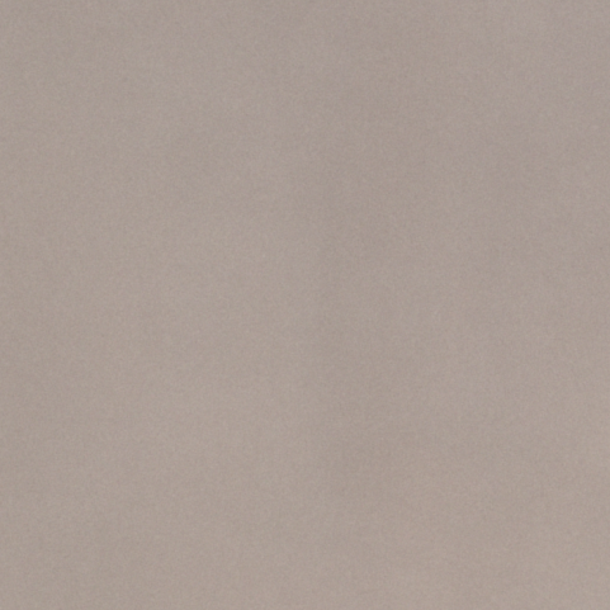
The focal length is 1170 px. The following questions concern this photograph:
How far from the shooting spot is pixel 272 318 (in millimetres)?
357

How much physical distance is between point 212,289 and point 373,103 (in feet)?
0.24

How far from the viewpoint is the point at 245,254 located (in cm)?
35.2

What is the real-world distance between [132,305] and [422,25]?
0.12 metres

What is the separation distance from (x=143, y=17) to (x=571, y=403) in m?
0.17

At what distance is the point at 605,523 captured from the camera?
0.37 meters

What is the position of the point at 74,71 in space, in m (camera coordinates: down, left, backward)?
(-0.067, 0.066, -0.342)

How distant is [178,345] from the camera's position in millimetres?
362

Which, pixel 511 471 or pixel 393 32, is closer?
pixel 393 32

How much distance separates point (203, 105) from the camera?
34.1 cm

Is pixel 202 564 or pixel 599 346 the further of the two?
pixel 202 564

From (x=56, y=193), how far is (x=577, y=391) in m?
0.17

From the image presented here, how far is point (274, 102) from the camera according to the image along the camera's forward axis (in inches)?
13.36

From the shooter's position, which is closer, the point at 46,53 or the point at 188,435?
the point at 46,53

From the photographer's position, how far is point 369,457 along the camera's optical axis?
36.7 cm

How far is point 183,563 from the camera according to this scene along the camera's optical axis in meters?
0.38

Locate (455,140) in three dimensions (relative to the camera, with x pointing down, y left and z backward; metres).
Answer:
(-0.047, -0.043, -0.338)

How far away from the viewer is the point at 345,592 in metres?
0.38

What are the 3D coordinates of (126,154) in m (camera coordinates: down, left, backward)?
(-0.044, 0.052, -0.347)

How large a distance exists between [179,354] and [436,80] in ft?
0.37
